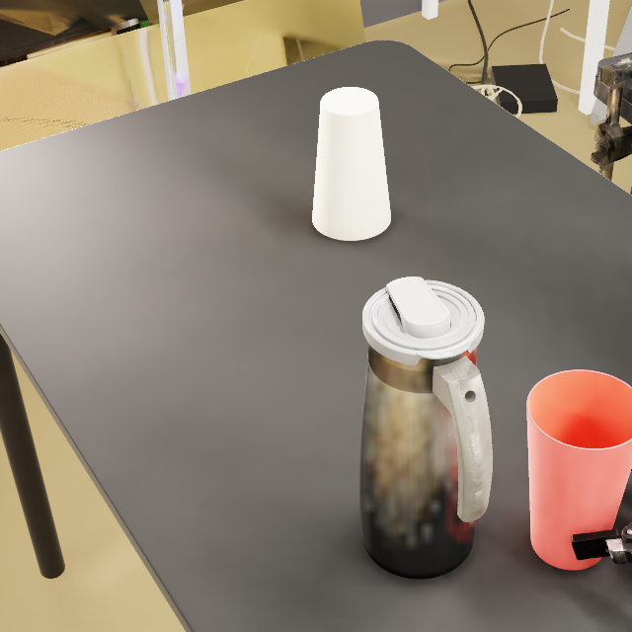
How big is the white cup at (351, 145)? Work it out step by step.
Real span: about 16.5 cm
Endpoints: (351, 86), (351, 240)
Apparent span = 240 - 86 = 154 px
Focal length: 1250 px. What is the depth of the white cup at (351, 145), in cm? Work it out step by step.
Distance from the camera = focal length * real span / apparent span = 1250 * 16.5 / 154 = 133.9 cm
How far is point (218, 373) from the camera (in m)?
1.20
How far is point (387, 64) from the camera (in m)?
1.69
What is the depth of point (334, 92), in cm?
132.3
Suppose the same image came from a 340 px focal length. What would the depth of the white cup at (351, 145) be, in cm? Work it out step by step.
Distance from the camera = focal length * real span / apparent span = 340 * 16.5 / 154 = 36.4 cm
